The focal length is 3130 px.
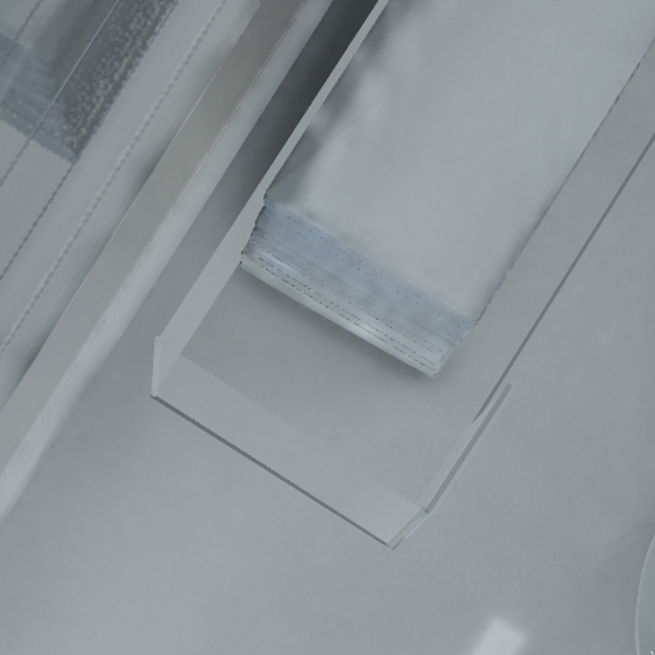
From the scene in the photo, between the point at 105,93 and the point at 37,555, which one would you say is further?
the point at 37,555

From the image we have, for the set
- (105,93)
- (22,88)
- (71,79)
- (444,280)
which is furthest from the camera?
(444,280)

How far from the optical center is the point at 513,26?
1073 millimetres

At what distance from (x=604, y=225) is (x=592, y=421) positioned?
0.078m

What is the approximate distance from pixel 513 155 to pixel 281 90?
188 millimetres

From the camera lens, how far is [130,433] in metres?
1.209

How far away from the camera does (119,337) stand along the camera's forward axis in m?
1.209

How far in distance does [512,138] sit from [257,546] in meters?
0.222

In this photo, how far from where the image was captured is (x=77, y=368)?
1.125 m

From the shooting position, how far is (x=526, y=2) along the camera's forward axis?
1.074 meters

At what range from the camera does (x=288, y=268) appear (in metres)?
1.164

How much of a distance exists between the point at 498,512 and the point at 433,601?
0.141 feet

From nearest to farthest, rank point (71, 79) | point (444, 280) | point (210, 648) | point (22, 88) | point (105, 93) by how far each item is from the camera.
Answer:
point (22, 88), point (71, 79), point (105, 93), point (444, 280), point (210, 648)

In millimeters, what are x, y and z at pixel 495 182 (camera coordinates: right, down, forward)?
(57, -49, 1064)

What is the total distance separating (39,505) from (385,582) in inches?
5.38

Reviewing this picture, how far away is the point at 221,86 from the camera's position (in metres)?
1.128

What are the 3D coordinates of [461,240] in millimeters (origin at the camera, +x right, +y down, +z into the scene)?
(45, -29, 1061)

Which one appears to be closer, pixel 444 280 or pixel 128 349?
pixel 444 280

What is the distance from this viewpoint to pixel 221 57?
111.2cm

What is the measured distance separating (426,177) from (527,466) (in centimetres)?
19.1

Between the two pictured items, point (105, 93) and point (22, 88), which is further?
point (105, 93)

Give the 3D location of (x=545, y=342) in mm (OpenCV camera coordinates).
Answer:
(85, 6, 1224)

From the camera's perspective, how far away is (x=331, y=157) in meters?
1.062
